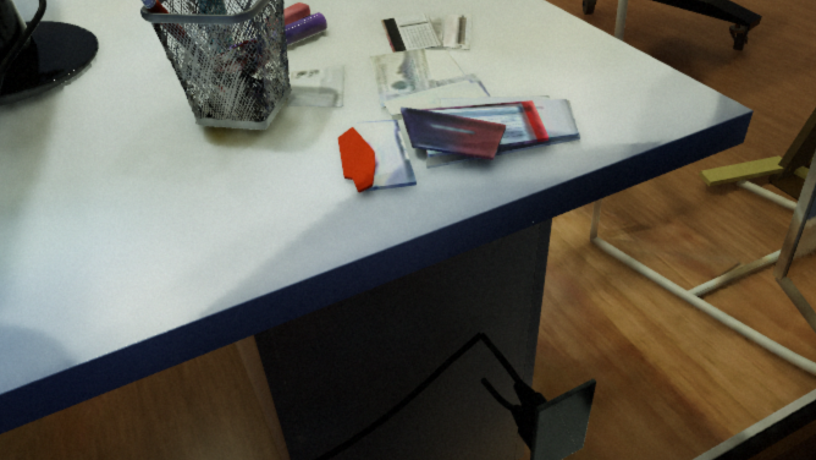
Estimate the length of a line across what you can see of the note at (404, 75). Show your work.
True size ≈ 5.6 cm
Edge pixels: (375, 82), (432, 69)
Size in the image = sqrt((432 - 375)^2 + (82 - 69)^2) = 58 px
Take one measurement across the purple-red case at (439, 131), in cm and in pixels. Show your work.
True size ≈ 7.7 cm
Edge pixels: (405, 126), (500, 142)
Size in the image = sqrt((500 - 405)^2 + (142 - 126)^2) = 96 px
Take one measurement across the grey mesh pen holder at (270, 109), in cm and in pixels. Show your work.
True size ≈ 10.3 cm
Edge pixels: (165, 51), (286, 46)
Size in the image = sqrt((286 - 165)^2 + (51 - 46)^2) = 121 px
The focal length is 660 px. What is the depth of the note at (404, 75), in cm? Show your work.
Distance from the camera = focal length * true size / size in the image = 660 * 5.6 / 58 = 63.7 cm
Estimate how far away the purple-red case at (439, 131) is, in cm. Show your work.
Distance from the camera = focal length * true size / size in the image = 660 * 7.7 / 96 = 52.9 cm
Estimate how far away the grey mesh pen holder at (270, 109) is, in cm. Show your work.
Distance from the camera = focal length * true size / size in the image = 660 * 10.3 / 121 = 56.2 cm
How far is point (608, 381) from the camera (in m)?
1.201
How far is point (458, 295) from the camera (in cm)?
76.8
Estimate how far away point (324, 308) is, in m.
0.681
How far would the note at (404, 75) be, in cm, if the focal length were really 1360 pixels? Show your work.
Distance from the camera = focal length * true size / size in the image = 1360 * 5.6 / 58 = 131.3 cm
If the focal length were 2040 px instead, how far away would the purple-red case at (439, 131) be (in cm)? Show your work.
Distance from the camera = focal length * true size / size in the image = 2040 * 7.7 / 96 = 163.6 cm
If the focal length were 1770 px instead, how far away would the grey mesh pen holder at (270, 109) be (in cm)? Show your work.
Distance from the camera = focal length * true size / size in the image = 1770 * 10.3 / 121 = 150.7 cm
